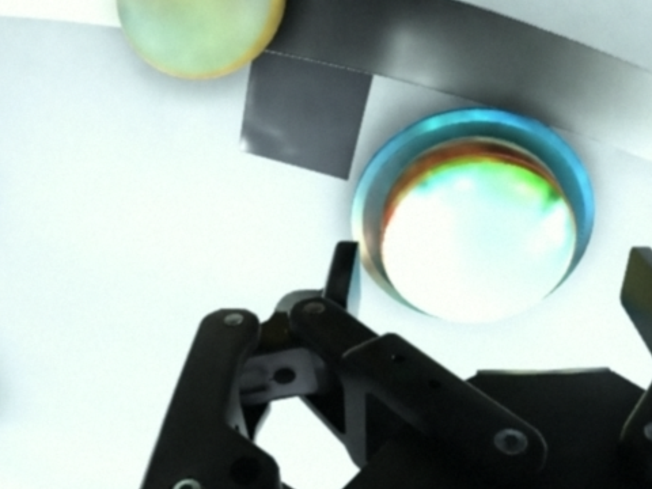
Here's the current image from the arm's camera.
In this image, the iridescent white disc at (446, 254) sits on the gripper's left.
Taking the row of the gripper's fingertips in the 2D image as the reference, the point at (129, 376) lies below it.
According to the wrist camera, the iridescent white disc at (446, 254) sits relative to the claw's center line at 0.7 centimeters down.
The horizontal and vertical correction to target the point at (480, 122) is 0.4 centimeters to the left and 3.8 centimeters up.
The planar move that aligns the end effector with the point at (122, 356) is 19.1 centimeters to the left and 9.9 centimeters down.
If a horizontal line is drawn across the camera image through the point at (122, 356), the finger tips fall above it.
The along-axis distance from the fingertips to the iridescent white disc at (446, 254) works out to 0.9 centimeters.
